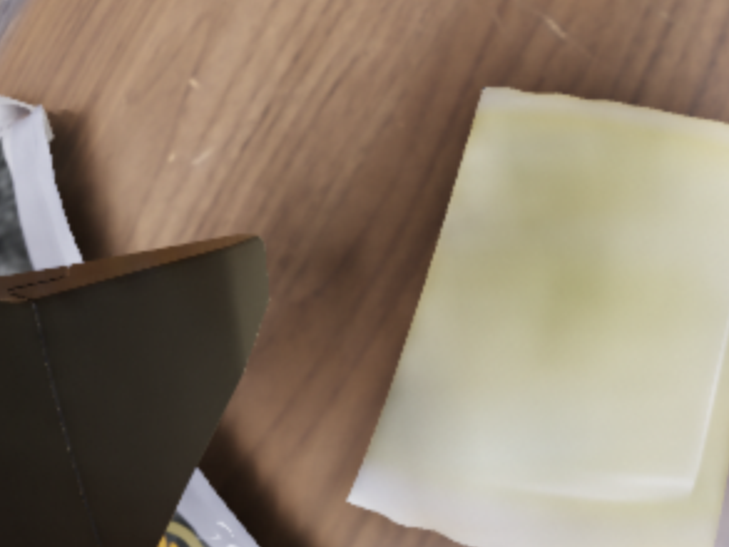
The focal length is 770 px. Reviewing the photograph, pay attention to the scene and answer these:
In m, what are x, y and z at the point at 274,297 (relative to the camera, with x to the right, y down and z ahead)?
(-0.023, 0.006, 0.196)

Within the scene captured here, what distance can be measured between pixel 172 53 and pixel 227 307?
142 millimetres

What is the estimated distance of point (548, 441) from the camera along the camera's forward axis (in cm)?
15.1

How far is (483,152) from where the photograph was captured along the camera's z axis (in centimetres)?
16.2

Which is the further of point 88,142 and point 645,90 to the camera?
point 88,142

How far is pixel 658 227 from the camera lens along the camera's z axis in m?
0.148

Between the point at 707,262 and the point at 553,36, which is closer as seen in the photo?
the point at 707,262

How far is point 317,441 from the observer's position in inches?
7.42

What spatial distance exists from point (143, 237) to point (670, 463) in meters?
0.149

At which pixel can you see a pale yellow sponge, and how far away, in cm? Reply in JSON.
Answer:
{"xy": [618, 212], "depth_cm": 15.1}

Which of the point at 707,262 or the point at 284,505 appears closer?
the point at 707,262

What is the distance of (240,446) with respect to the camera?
0.195 m

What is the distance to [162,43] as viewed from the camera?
219 mm

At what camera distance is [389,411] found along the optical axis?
163 mm

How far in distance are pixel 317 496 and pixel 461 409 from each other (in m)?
0.052

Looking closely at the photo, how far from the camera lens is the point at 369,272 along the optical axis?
0.189m

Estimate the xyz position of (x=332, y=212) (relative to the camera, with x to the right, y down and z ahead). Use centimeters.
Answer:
(-0.8, -1.5, 19.4)

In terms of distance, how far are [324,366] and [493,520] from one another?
5.8 cm
